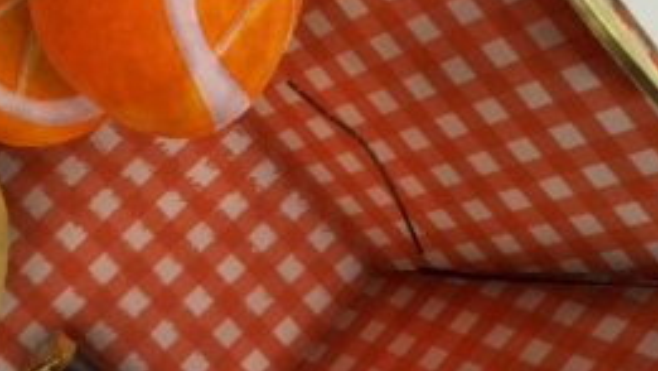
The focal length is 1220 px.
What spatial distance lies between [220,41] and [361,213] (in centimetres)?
9.8

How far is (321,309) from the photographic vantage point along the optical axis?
29.0cm

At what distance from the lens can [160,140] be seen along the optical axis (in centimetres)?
27.3

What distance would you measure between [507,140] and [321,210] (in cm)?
6.1

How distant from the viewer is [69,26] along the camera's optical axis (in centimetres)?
19.4

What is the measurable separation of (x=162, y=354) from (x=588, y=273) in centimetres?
9.4

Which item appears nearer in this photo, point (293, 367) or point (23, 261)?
point (23, 261)

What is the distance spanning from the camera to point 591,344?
0.806 ft

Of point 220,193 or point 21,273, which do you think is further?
point 220,193

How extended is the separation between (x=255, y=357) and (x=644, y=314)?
87 mm

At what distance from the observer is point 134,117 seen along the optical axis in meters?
0.199

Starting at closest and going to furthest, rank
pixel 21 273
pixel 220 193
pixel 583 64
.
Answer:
pixel 583 64 → pixel 21 273 → pixel 220 193

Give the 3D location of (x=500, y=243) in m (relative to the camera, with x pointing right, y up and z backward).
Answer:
(0.036, -0.013, -0.268)

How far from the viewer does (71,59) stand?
0.648ft

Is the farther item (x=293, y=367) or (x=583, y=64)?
(x=293, y=367)

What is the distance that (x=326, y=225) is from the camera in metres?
0.291

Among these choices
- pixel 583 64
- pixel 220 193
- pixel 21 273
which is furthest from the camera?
pixel 220 193

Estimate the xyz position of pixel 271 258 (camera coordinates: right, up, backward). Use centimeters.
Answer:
(-1.4, -1.7, -28.4)

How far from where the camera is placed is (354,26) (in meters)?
0.242

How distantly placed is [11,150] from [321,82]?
6.8 centimetres

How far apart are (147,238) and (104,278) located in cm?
1.3

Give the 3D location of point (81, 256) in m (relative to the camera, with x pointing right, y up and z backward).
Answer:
(-0.054, -0.015, -0.264)

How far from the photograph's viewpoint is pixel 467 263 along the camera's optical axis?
0.278 meters
